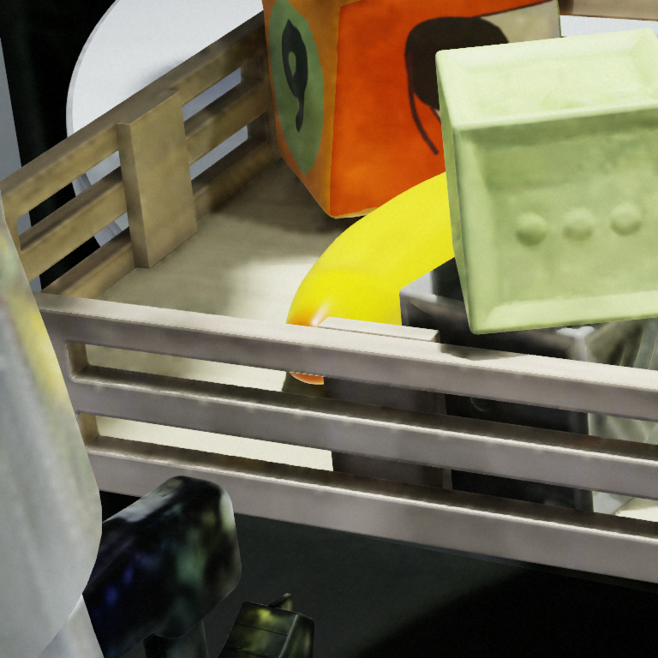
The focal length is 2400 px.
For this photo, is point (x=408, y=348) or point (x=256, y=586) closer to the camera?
Point (x=408, y=348)
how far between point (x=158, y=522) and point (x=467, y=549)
12.2 centimetres
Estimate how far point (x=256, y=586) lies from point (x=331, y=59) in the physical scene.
135.4 centimetres
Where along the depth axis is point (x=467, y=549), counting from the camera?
58.6 centimetres
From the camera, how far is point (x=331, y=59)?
73.8 centimetres
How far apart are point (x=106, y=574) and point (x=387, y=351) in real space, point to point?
12.3 centimetres
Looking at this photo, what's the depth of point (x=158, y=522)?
48.6 centimetres
